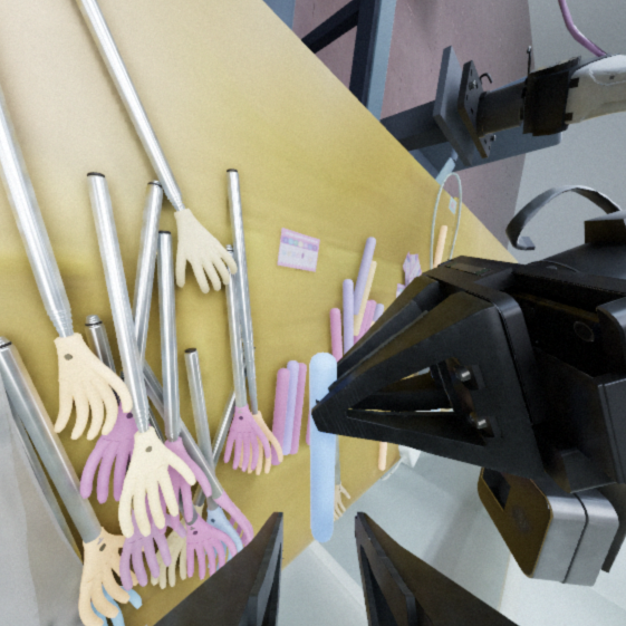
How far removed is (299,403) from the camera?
0.986 feet

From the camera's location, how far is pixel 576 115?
361mm

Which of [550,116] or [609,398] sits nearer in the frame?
[609,398]

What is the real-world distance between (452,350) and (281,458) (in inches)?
8.70

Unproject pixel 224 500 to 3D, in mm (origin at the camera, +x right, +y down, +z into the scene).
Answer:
(-73, 154, 221)

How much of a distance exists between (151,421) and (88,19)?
234 mm

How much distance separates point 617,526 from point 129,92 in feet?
0.976

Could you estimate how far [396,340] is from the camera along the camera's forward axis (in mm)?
106

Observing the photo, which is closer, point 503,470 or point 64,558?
point 503,470

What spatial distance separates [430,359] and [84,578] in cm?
25.0

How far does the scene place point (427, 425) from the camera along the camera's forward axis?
113 mm

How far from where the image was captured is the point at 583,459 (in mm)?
84

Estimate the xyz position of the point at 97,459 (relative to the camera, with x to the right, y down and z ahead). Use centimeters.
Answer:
(-13.2, 8.9, 16.1)

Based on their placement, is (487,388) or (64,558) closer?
(487,388)

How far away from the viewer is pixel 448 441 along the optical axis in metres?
0.105

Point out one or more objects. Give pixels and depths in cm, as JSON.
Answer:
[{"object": "blue rod", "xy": [319, 523], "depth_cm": 14.3}, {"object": "pink back scratcher", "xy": [172, 435], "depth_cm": 18.3}]

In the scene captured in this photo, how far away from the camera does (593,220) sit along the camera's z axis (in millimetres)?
104

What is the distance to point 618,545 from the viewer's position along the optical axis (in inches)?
4.18
